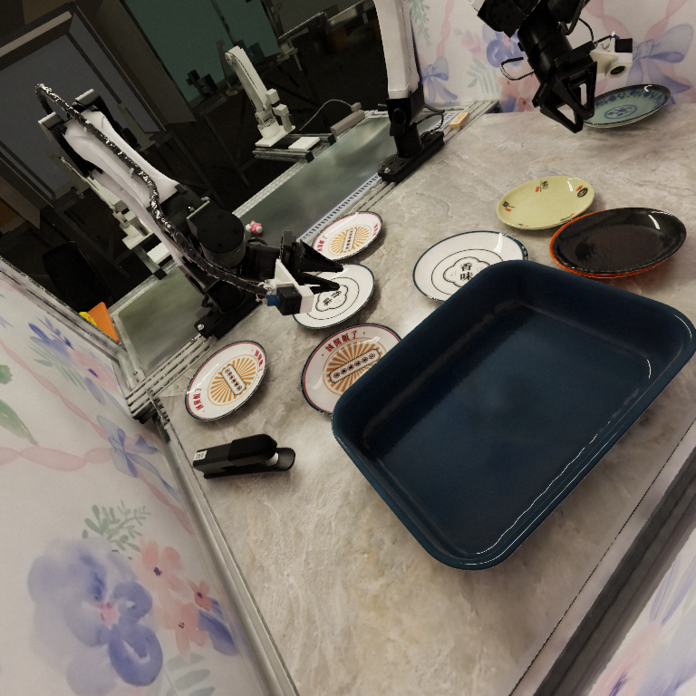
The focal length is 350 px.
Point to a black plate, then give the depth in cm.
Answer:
(658, 241), 49.0 cm

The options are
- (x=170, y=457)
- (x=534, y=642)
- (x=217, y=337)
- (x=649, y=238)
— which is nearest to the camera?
(x=534, y=642)

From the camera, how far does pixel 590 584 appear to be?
321mm

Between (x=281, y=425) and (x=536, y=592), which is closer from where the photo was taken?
(x=536, y=592)

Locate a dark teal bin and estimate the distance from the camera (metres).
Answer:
[447,425], 0.453 metres

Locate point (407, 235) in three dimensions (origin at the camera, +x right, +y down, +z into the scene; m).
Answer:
(0.127, -0.241, 0.758)

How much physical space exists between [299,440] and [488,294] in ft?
1.16

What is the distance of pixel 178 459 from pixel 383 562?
0.45 metres

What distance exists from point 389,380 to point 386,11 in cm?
74.3

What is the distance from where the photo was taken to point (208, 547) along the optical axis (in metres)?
0.53

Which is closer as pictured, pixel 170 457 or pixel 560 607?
pixel 560 607

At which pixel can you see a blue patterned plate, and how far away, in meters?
(609, 107), 0.756 meters

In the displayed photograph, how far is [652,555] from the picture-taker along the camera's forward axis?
0.36m

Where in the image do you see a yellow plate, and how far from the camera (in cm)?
[532, 200], 66.3 cm

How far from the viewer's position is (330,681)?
0.34 metres

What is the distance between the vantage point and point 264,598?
412mm

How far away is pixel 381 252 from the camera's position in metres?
0.76

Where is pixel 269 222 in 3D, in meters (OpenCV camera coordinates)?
(-0.239, -0.383, 1.081)

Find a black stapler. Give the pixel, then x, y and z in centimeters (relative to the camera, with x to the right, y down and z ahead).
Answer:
(254, 448), at (-12.7, 13.5, 47.9)

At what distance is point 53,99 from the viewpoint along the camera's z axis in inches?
19.69

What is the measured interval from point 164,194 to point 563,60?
0.66 m

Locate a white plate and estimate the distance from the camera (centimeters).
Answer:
(231,378), 67.7 centimeters

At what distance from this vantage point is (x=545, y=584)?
0.33m
